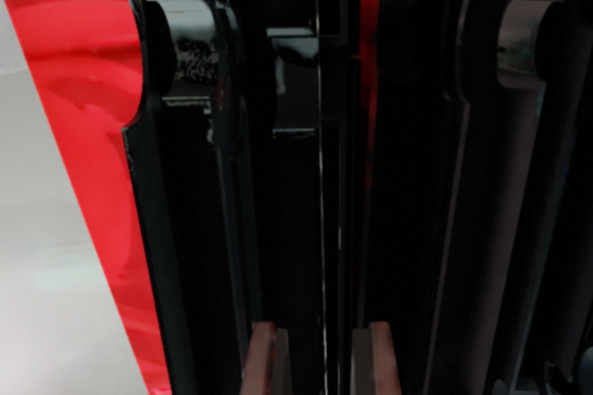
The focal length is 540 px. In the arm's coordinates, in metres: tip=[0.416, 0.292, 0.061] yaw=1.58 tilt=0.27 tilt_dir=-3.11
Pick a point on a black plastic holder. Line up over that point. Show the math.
Black plastic holder: at (390, 192)
Going straight down, the gripper lands at: (327, 204)
Offset right in the picture ≈ 0.023 m
Offset up in the picture ≈ 0.005 m
Picture right, in the arm's axes = (cos(yaw), sin(yaw)) = (cos(1.58), sin(1.58)) = (-0.009, 1.000)
Picture up, in the arm's axes = (-sin(yaw), cos(yaw)) = (-1.000, -0.009)
Move = offset right × picture right + offset up × picture up = 0.023 × (-0.009, 1.000) + 0.005 × (-1.000, -0.009) = (-0.005, 0.023) m
New position = tip + move = (0.416, 0.292) + (-0.005, 0.023) = (0.411, 0.315) m
Length of the move = √((-0.005)² + 0.023²) = 0.024 m
Lined up to begin with (within 0.02 m)? 0.024 ≥ 0.02, so no
